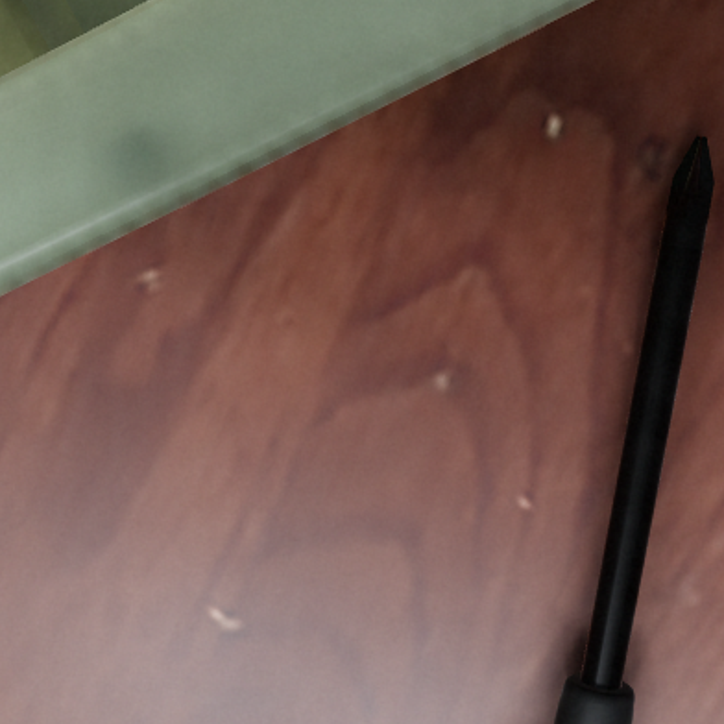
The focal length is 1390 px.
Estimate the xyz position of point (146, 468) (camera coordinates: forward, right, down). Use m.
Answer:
(0.177, -0.027, 0.013)

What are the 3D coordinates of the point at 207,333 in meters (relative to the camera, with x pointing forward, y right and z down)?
(0.174, -0.019, -0.003)

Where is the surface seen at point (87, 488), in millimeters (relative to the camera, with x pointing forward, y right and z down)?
(178, -35, 16)

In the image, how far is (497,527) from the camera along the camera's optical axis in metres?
0.174

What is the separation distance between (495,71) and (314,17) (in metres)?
0.085

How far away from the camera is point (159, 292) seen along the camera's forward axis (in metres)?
0.173

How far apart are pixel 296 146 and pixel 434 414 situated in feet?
0.295

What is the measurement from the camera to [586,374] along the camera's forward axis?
170 millimetres

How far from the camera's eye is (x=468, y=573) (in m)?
0.175

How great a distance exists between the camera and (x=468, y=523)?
17.4 centimetres

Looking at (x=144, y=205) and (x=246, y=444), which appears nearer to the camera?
(x=144, y=205)

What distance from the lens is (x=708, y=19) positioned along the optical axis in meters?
0.162

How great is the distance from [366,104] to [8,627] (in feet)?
0.392

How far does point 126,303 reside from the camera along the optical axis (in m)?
0.174

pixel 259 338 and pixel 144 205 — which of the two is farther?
pixel 259 338

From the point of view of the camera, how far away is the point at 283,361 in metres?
0.173

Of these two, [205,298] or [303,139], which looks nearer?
[303,139]

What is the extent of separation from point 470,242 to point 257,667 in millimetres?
61

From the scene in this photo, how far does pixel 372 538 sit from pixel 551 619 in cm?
2.5

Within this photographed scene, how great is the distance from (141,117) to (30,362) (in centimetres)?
9.7

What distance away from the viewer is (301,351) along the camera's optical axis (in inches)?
6.81
